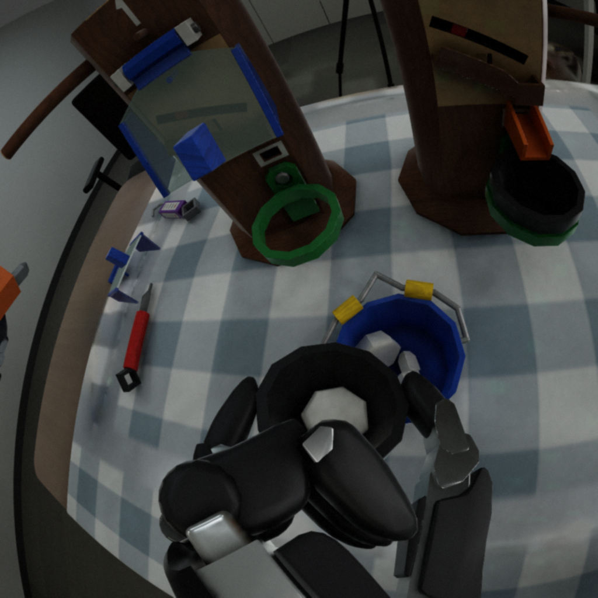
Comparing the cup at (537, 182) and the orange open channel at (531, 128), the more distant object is the cup.
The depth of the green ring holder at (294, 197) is 22.7 cm.
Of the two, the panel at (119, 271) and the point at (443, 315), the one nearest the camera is the point at (443, 315).
